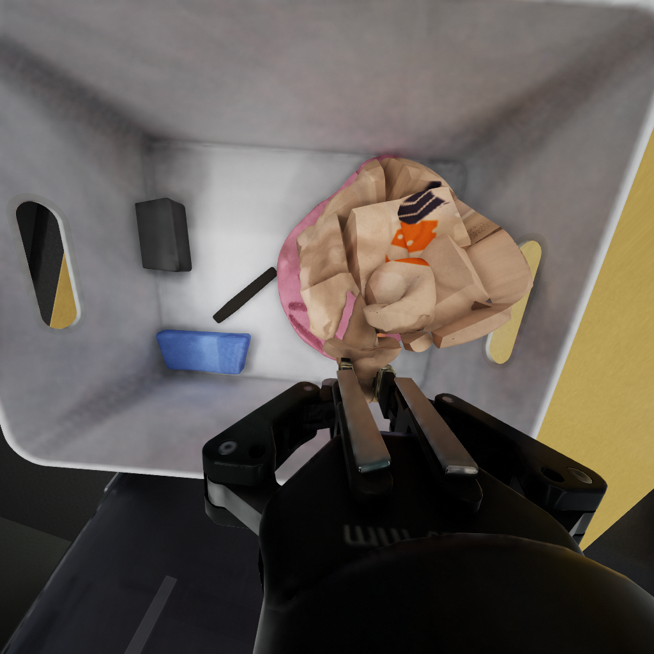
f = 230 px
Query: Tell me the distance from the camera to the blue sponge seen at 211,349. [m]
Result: 0.29 meters
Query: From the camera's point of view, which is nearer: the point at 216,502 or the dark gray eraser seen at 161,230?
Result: the point at 216,502
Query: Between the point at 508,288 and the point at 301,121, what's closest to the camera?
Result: the point at 508,288
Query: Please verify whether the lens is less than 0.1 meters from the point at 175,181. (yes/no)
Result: no
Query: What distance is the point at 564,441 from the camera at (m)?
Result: 0.34 meters
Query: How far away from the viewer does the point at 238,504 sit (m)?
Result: 0.07 meters
